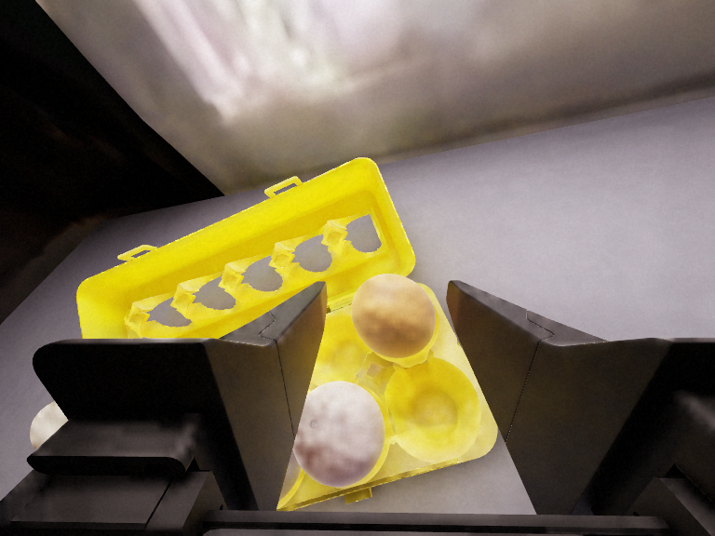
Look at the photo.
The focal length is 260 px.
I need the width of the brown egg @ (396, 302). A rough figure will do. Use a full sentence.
From the image, the width of the brown egg @ (396, 302) is estimated at 4 cm.

